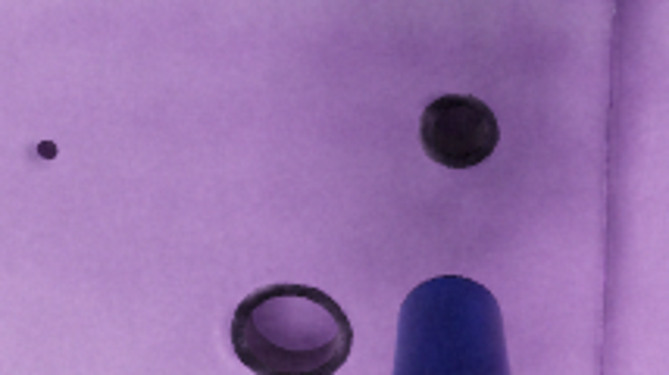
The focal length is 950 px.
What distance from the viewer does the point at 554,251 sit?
0.16 m

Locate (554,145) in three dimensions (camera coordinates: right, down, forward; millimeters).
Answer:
(36, -7, 153)

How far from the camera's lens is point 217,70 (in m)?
0.15

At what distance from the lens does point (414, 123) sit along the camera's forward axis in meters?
0.15

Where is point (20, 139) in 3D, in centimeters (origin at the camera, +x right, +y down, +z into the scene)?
(-5.1, -0.8, 16.1)

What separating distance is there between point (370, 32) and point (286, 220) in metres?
0.04

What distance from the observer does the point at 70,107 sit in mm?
158

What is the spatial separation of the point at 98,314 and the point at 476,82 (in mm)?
79

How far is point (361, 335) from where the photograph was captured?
0.17 metres

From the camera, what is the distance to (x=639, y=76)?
15.6 centimetres

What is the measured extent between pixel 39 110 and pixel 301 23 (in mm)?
45

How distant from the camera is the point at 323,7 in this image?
14.8 cm

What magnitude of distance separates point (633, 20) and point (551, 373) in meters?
0.07

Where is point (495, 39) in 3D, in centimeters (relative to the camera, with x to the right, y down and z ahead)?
(2.5, -2.3, 14.7)

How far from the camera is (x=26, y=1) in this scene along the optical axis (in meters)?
0.15

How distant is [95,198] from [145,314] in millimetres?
23

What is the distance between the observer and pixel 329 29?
14.9cm
